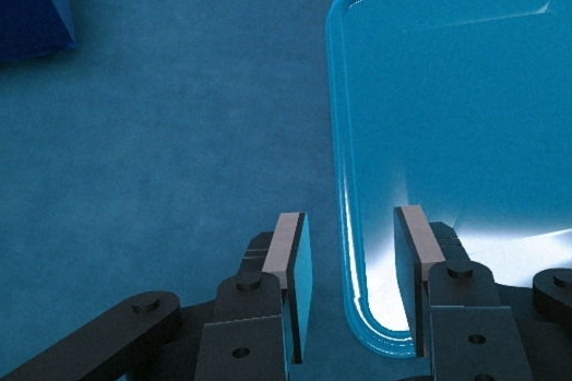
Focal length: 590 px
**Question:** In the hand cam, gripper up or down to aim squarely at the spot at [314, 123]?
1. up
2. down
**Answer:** 1

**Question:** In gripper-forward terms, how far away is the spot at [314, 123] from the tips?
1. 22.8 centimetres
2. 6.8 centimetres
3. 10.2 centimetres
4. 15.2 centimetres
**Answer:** 2

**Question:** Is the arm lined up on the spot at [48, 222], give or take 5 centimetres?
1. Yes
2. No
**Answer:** 2

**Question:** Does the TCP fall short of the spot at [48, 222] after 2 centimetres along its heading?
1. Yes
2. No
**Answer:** 1

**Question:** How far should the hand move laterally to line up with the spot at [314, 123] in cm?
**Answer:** 1.2 centimetres left

